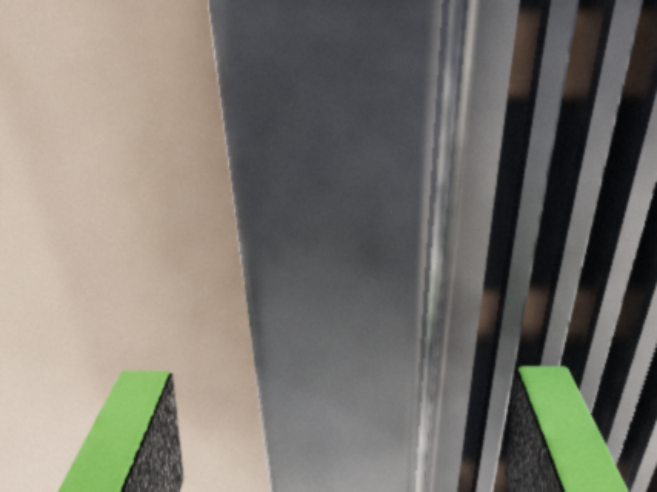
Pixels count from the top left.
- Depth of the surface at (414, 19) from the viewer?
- 0.077 metres from the camera.
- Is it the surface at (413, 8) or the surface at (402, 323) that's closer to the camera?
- I'd say the surface at (413, 8).
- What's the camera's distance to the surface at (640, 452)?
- Estimated at 0.149 metres.
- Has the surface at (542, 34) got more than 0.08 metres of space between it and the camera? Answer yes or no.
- Yes.
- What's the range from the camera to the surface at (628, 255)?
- The camera is 0.118 metres from the surface at (628, 255).
